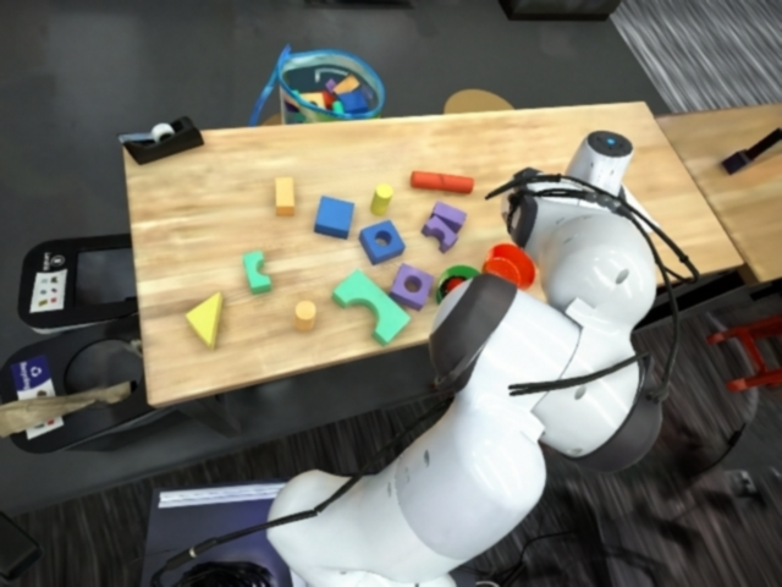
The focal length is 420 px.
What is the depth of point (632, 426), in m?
0.343
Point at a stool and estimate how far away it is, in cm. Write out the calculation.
Position in the image: (760, 378)
Endpoints: (743, 325), (760, 385)
Size in pixels = √((760 - 743)² + (385 - 325)²) = 62 px
Actual size ≈ 30.0 cm
Depth = focal length × actual size / size in pixels = 420 × 30.0 / 62 = 203.2 cm
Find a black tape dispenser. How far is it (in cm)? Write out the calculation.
Position in the image: (143, 149)
Endpoints: (127, 150), (199, 130)
Size in pixels = √((199 - 127)² + (150 - 130)²) = 75 px
Actual size ≈ 14.8 cm
Depth = focal length × actual size / size in pixels = 420 × 14.8 / 75 = 82.9 cm
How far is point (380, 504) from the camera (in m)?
0.397
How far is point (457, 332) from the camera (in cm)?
36.0
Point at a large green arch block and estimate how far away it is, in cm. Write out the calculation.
Position in the image: (386, 330)
Endpoints: (343, 281), (398, 333)
Size in pixels = √((398 - 343)² + (333 - 281)²) = 76 px
Actual size ≈ 15.3 cm
Depth = focal length × actual size / size in pixels = 420 × 15.3 / 76 = 84.6 cm
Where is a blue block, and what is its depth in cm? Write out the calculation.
Position in the image: (376, 232)
Endpoints: (373, 225), (390, 259)
Size in pixels = √((390 - 373)² + (259 - 225)²) = 38 px
Actual size ≈ 8.3 cm
Depth = focal length × actual size / size in pixels = 420 × 8.3 / 38 = 91.7 cm
